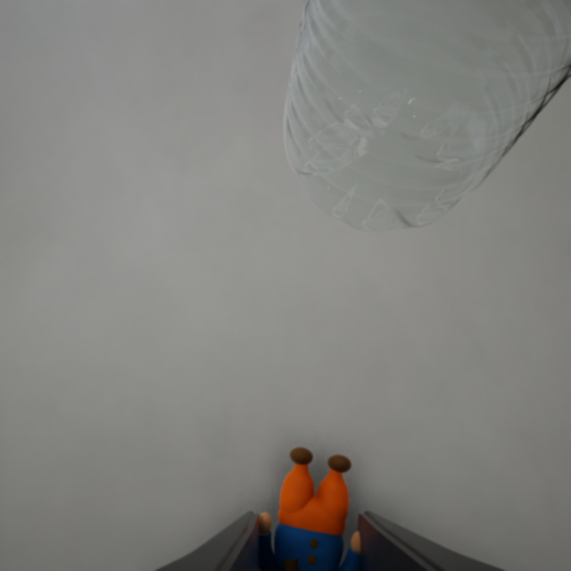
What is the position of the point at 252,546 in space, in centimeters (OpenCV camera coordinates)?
(-0.6, 4.4, 7.1)

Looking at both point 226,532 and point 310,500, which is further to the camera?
point 310,500

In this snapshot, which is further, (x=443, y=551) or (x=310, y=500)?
(x=310, y=500)

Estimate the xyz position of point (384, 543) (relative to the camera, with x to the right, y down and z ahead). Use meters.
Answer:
(0.016, 0.041, 0.067)

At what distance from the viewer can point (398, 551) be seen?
0.199 feet

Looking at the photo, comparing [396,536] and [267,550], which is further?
[267,550]

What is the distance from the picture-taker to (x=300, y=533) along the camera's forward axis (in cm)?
8.8

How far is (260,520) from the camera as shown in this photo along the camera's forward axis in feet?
0.291

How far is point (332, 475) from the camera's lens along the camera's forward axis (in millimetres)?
95

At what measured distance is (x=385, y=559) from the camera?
6.7 cm

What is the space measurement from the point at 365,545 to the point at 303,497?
15 mm

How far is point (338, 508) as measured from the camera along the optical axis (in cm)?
9.0

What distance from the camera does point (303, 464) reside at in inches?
3.73

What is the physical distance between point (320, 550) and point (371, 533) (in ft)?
0.053

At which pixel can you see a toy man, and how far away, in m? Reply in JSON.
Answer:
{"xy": [308, 525], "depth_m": 0.088}

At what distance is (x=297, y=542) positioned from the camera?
3.43 inches
